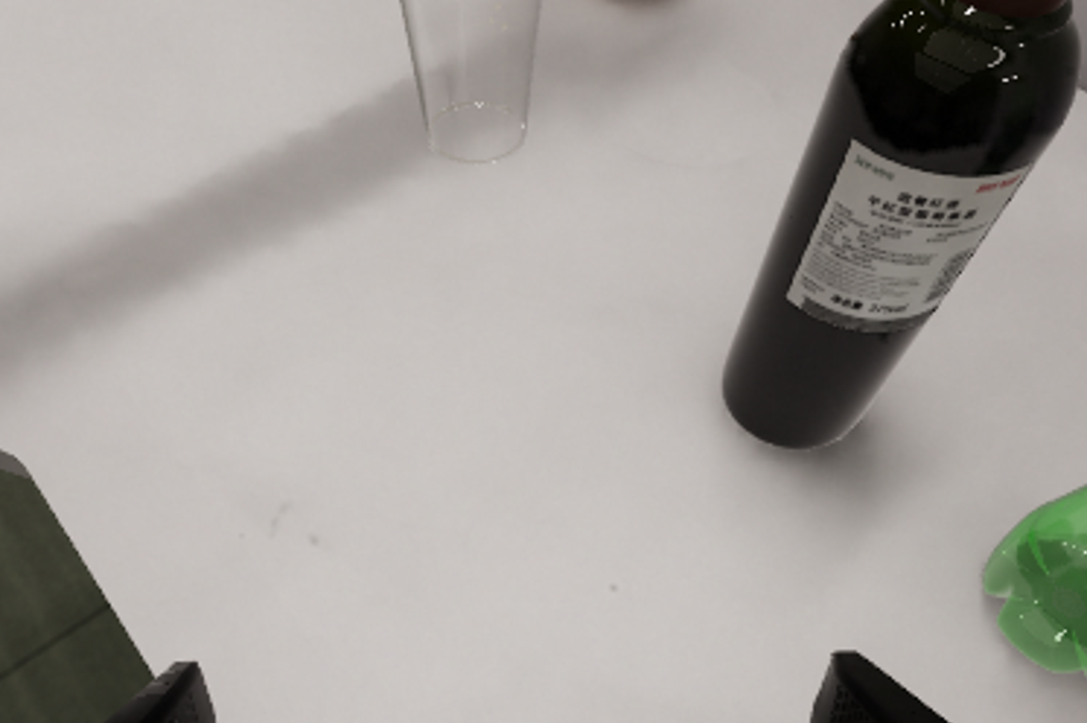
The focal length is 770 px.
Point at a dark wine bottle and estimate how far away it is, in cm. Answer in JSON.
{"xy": [837, 284], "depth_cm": 24.3}
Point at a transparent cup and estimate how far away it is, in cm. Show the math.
Position in the image: (479, 106)
Endpoints: (407, 39), (539, 39)
Apparent size = 539 - 407 = 132 px
Physical size ~ 6.2 cm
Depth = focal length * physical size / apparent size = 770 * 6.2 / 132 = 36.2 cm
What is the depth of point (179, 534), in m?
0.303
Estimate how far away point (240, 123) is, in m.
0.437
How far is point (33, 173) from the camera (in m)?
0.416
